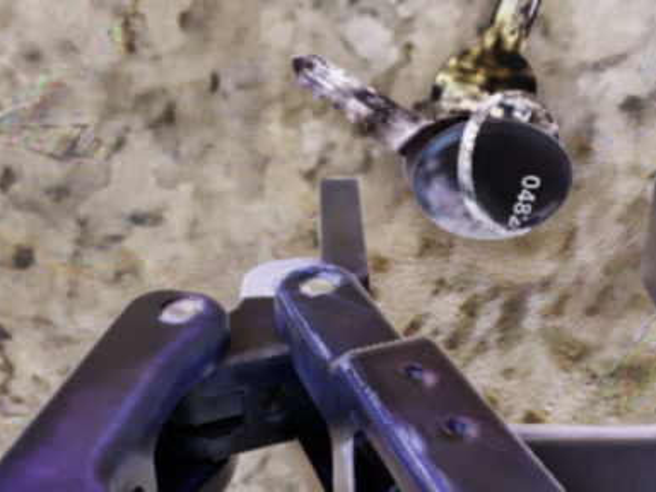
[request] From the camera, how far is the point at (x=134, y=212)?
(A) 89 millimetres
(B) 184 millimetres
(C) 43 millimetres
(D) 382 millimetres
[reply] (B) 184 millimetres
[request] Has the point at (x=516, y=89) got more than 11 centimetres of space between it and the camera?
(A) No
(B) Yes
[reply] (B) Yes
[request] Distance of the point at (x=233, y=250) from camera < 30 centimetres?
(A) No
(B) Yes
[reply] (B) Yes
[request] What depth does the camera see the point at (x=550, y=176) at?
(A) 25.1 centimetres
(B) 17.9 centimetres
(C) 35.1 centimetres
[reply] (B) 17.9 centimetres
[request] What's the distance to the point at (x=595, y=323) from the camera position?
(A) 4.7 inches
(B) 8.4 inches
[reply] (B) 8.4 inches
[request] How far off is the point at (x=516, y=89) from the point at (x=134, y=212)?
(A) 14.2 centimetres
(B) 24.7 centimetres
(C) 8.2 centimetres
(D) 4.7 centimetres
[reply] (C) 8.2 centimetres
